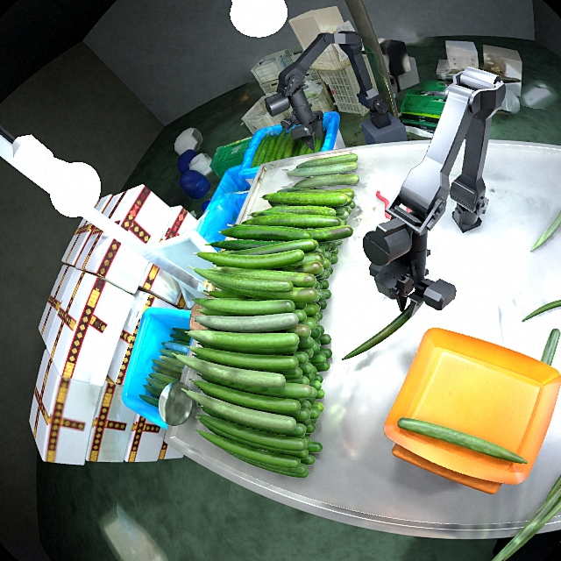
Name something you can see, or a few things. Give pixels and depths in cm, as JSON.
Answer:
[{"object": "thin cucumber", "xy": [373, 340], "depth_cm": 51.9}]

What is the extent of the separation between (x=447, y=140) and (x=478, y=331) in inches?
15.84

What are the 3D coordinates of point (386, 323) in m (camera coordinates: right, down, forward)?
(0.244, 0.098, 0.572)

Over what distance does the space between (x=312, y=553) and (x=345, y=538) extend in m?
0.220

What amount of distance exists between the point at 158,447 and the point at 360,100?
6.384 feet

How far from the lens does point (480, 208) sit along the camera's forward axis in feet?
1.496

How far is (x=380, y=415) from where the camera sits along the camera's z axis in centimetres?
48.7

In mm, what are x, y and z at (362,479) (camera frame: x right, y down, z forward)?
(175, 427, 435)

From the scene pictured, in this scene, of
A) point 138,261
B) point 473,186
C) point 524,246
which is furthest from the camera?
point 138,261

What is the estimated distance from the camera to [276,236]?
1.953 feet

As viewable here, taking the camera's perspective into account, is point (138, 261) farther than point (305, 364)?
Yes

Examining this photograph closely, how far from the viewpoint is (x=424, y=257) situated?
42.1 centimetres

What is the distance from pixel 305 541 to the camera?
927mm

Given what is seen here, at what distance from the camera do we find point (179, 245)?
86.1 centimetres

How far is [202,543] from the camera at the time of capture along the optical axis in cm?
109.0

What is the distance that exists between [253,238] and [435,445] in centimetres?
57.5

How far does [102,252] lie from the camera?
935mm

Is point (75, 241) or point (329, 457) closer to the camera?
point (329, 457)
